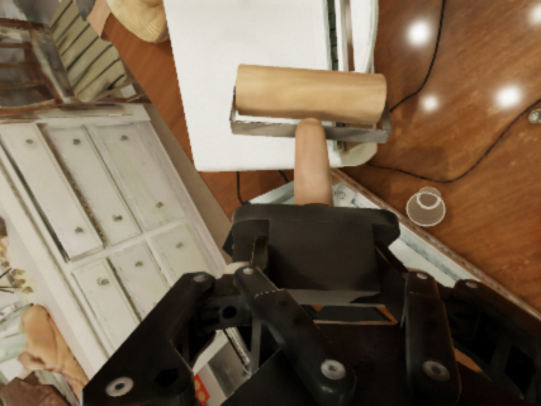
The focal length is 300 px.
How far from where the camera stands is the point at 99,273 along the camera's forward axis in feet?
4.600

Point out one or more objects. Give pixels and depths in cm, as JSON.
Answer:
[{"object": "drawer", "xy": [117, 225], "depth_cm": 155.6}, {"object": "chair", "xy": [85, 51], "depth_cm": 138.1}]

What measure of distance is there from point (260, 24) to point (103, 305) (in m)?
1.423

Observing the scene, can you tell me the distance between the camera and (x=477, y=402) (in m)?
0.069

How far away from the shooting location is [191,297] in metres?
0.103

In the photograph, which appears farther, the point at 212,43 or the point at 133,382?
the point at 212,43

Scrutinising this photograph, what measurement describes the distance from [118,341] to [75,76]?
1250 mm

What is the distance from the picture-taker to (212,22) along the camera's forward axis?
0.358m

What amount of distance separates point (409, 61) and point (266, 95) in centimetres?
32.1

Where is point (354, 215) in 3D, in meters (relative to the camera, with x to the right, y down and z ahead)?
(0.048, 0.007, 0.164)

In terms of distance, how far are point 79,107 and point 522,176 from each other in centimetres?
189.5

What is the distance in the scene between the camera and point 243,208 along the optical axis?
0.168 metres

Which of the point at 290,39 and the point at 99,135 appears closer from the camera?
the point at 290,39

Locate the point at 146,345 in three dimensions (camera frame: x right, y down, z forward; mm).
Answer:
(-33, 38, 82)

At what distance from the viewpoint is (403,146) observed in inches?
18.30

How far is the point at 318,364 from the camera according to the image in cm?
7.1

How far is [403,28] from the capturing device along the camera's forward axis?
0.421m

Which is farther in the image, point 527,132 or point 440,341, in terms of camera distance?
point 527,132
